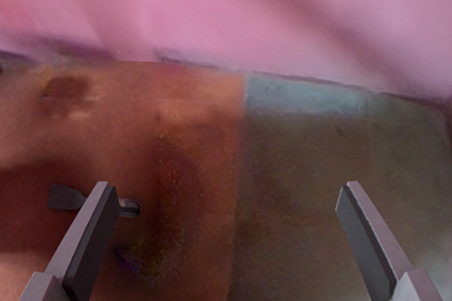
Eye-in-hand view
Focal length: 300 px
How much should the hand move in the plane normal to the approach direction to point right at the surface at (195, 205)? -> 4.6 centimetres left and 26.1 centimetres down.
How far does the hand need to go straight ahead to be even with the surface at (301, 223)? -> 27.8 centimetres.
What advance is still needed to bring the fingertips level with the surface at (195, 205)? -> 30.4 centimetres.
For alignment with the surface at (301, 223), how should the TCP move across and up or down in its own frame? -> 13.4 centimetres right and 28.2 centimetres down.
